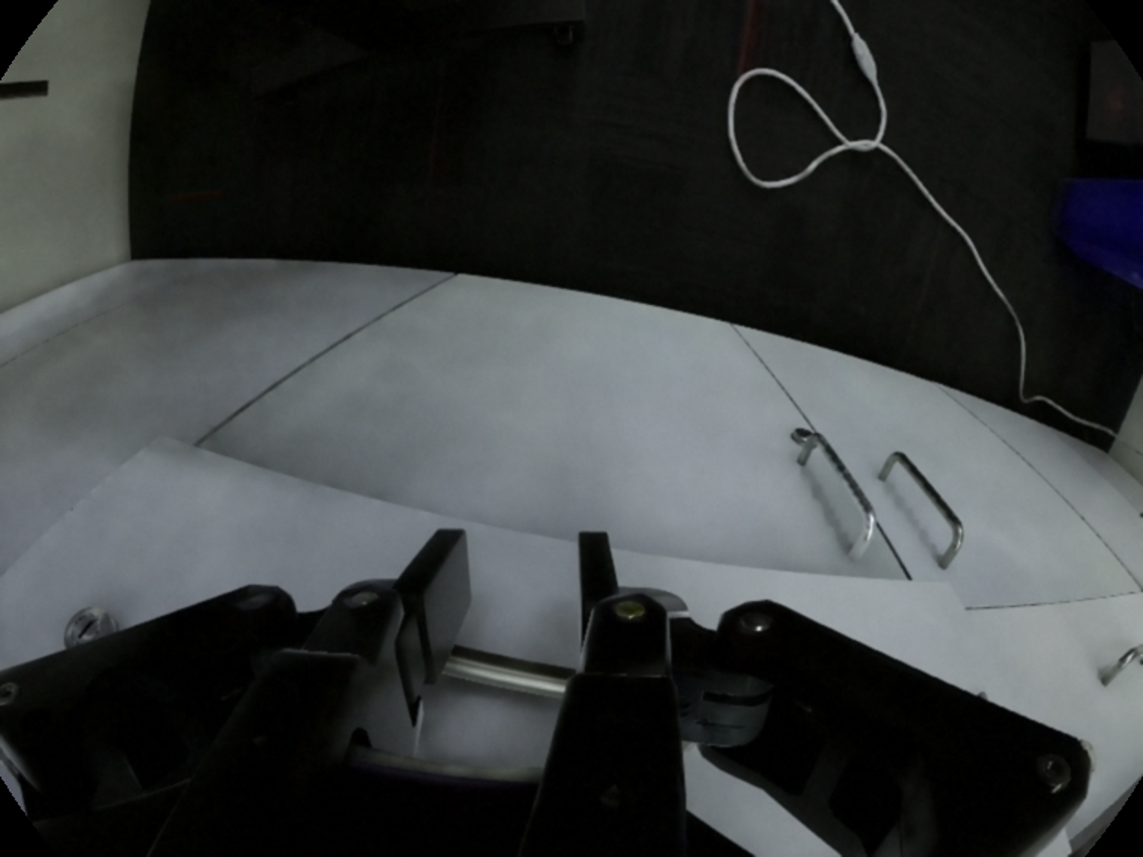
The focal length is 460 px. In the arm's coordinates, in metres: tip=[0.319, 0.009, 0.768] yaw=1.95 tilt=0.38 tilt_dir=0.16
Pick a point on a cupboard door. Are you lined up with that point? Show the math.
Cupboard door: pixel (944, 514)
Where the gripper would land: (601, 249)
Offset right in the picture ~ 0.244 m
Offset up in the picture ~ -0.070 m
Picture right, in the arm's axes = (cos(yaw), sin(yaw)) = (cos(1.95), sin(1.95)) = (-0.370, 0.929)
Picture up, in the arm's axes = (-sin(yaw), cos(yaw)) = (-0.929, -0.370)
Move = offset right * picture right + offset up * picture up = 0.244 * (-0.370, 0.929) + (-0.070) * (-0.929, -0.370) = (-0.025, 0.253) m
Goal = tip + move = (0.319, 0.009) + (-0.025, 0.253) = (0.294, 0.262) m
Distance to move = sqrt((-0.025)**2 + 0.253**2) = 0.254 m
Lined up (within 0.02 m)? 0.254 >= 0.02, so no
